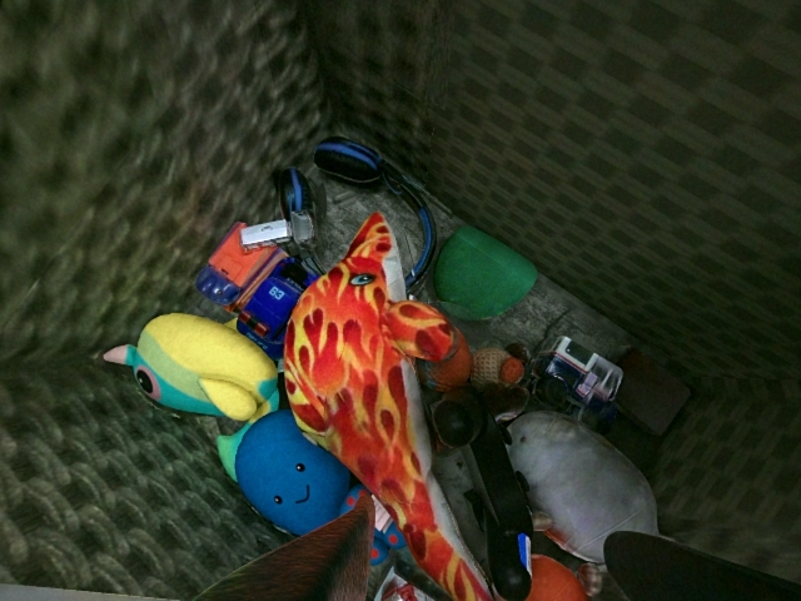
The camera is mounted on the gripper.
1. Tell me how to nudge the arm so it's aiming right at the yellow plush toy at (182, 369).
Slide 210 millimetres to the left and 58 millimetres up.
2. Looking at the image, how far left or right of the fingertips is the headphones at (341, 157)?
Just about 96 millimetres to the left.
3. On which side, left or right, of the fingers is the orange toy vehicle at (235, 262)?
I'd say left.
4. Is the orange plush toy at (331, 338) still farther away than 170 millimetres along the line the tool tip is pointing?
no
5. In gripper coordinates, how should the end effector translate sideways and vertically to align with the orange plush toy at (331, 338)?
The sideways and vertical offset from the gripper's axis to the orange plush toy at (331, 338) is 85 millimetres to the left and 80 millimetres up.
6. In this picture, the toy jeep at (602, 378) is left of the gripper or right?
For the toy jeep, it's right.
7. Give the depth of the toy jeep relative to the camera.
It's 333 millimetres away.
